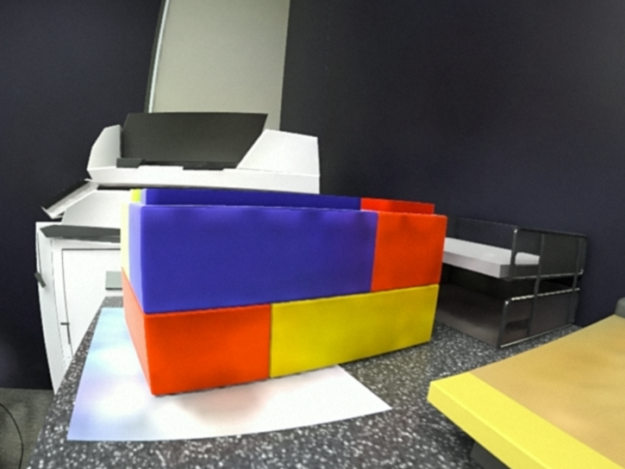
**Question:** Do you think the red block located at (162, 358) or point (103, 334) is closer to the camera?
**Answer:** The red block located at (162, 358).

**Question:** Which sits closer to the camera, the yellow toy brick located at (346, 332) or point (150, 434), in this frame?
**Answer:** Point (150, 434).

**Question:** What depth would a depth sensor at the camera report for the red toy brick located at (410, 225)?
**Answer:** About 12.7 inches.

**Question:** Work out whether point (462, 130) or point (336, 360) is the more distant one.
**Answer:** Point (462, 130).

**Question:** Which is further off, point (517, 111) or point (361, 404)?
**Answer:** Point (517, 111).

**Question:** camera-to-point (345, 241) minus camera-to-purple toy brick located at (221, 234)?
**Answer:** About 2.1 inches.

